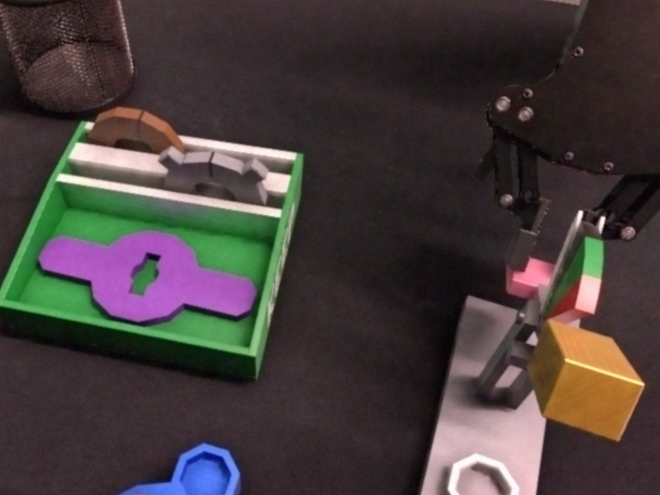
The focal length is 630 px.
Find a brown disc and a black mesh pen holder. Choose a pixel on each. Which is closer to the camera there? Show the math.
Brown disc: pixel (117, 122), depth ≈ 36.3 cm
Black mesh pen holder: pixel (91, 90), depth ≈ 43.8 cm
Depths: 36.3 < 43.8
Answer: brown disc
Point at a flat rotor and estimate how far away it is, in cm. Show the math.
Position in the image: (226, 175)
Edge pixels: (165, 167), (262, 183)
Apparent size = √((262 − 165)² + (183 − 167)²) = 98 px
Actual size ≈ 5.4 cm
Distance = focal length × actual size / apparent size = 630 × 5.4 / 98 = 34.7 cm
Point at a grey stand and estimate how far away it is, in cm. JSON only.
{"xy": [481, 397], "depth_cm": 31.0}
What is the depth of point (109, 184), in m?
0.361
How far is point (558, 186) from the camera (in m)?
0.406
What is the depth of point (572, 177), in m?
0.410
